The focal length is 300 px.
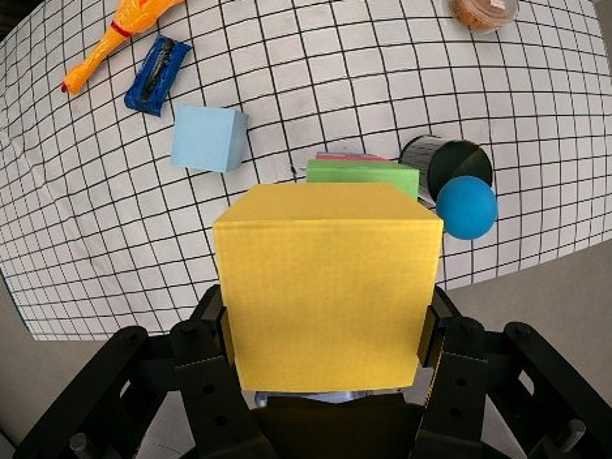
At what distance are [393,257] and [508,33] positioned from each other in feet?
1.527

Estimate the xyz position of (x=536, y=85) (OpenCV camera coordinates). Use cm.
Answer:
(35.3, -22.5, 33.1)

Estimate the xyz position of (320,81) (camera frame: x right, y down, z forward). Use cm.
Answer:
(1.8, -18.8, 35.1)

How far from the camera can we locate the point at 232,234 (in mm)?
87

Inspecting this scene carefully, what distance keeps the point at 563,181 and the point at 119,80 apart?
72.0cm

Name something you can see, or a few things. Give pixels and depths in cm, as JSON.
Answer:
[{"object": "clear plastic jar", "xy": [469, 18], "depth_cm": 28.5}, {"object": "light blue cube", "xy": [195, 145], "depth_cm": 31.2}, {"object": "blue ball", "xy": [470, 202], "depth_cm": 23.5}, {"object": "orange rubber chicken", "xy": [142, 1], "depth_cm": 26.7}, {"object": "yellow cube", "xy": [317, 282], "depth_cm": 9.2}]

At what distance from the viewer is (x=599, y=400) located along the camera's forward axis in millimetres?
40

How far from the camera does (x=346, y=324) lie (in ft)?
0.316

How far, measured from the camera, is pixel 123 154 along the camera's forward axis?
38.4cm

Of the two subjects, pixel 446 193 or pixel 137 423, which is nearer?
pixel 137 423

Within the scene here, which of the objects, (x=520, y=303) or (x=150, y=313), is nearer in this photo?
(x=150, y=313)

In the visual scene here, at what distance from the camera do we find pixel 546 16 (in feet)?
0.956

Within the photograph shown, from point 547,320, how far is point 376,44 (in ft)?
5.830

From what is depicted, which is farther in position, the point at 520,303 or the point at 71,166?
the point at 520,303

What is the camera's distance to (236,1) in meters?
0.319

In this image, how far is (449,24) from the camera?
317mm

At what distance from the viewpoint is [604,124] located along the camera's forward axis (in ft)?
1.094

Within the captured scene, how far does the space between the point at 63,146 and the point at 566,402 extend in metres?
0.606
